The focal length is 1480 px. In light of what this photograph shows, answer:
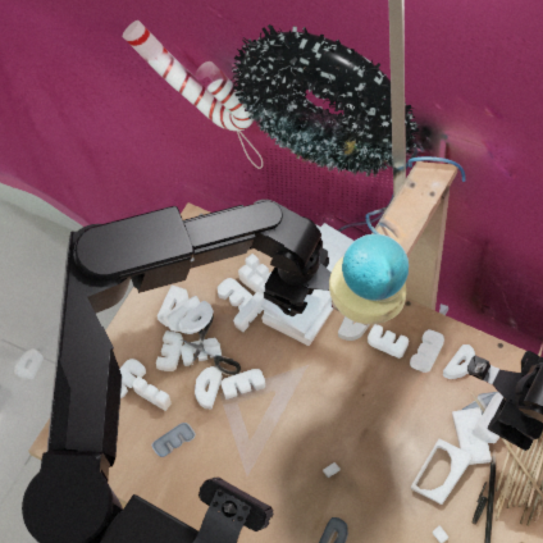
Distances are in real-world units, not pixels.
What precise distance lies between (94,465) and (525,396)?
61.5 centimetres

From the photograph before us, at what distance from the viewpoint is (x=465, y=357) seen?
239.1 centimetres

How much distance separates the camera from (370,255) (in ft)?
6.44

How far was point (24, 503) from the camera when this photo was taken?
1929mm

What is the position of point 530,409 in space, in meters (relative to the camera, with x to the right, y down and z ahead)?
(0.356, 0.189, 2.055)

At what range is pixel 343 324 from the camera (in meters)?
2.42

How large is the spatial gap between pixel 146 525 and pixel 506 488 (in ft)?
2.13

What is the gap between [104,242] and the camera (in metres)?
2.08

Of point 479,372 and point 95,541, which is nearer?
point 95,541

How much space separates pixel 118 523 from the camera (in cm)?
190.6

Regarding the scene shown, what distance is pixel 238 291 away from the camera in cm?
246.0

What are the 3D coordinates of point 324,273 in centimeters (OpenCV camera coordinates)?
(8.1, 0.3, 227.6)

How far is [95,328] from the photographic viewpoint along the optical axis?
204.5 cm

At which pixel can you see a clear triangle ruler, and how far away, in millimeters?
(282, 392), 2384 millimeters

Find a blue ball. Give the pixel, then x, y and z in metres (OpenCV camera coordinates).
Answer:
(382,279), at (0.146, 0.011, 1.963)

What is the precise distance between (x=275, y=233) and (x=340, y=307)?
195 millimetres

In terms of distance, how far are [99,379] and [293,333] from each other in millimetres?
483

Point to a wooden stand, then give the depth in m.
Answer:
[425,187], 2.138 m

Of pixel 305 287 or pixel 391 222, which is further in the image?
pixel 305 287

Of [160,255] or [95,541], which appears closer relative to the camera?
[95,541]
